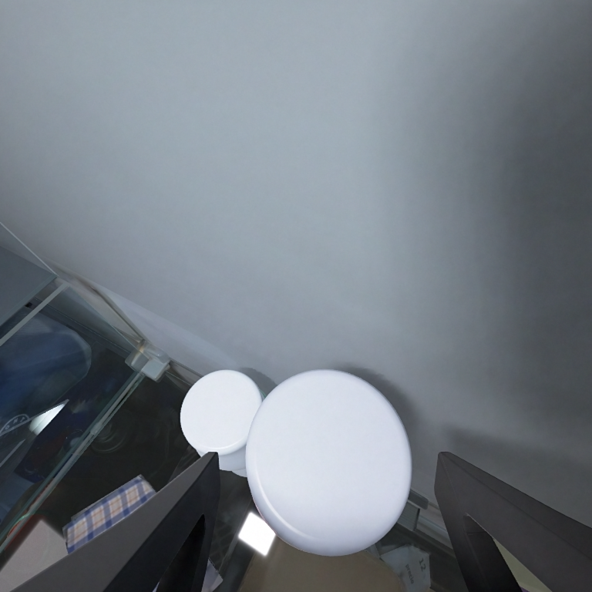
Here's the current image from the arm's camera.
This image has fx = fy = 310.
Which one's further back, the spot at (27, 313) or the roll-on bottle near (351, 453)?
The spot at (27, 313).
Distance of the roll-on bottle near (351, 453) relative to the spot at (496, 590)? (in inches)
Approximately 1.5 inches.
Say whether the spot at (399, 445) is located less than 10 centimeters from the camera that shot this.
Yes.
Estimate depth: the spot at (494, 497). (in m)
Approximately 0.063 meters.
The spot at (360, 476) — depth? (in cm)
Approximately 7.9 centimeters.
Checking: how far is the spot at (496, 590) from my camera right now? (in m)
Approximately 0.065 meters.
